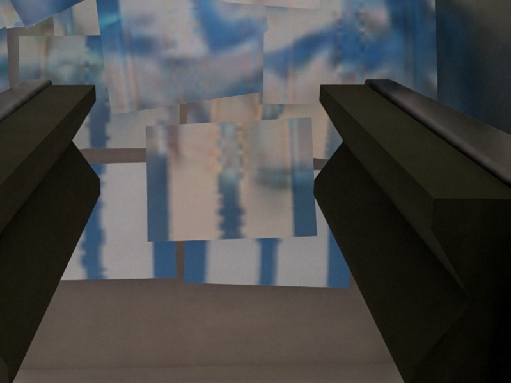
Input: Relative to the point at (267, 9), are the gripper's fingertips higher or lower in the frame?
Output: Lower
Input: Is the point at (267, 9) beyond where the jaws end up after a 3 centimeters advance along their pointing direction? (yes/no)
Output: No
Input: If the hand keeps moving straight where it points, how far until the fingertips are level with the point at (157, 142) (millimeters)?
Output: 10 millimeters
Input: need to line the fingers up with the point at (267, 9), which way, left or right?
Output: Right
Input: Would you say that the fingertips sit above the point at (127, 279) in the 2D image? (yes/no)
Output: Yes
